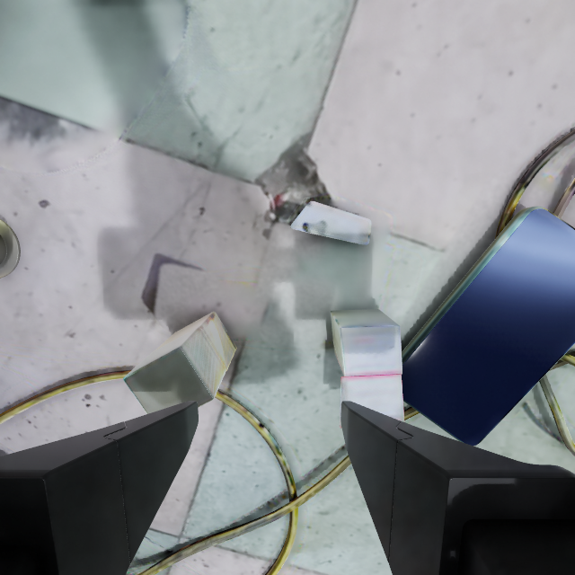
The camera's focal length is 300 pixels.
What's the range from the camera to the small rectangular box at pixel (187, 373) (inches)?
Its depth is about 6.3in.

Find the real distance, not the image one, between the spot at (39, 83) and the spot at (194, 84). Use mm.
It's about 103mm.

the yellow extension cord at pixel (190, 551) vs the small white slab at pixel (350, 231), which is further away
Farther: the yellow extension cord

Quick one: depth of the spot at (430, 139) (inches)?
8.3in from the camera.

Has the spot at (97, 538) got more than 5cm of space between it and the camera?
yes

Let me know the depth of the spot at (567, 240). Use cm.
Depth: 19.8cm.

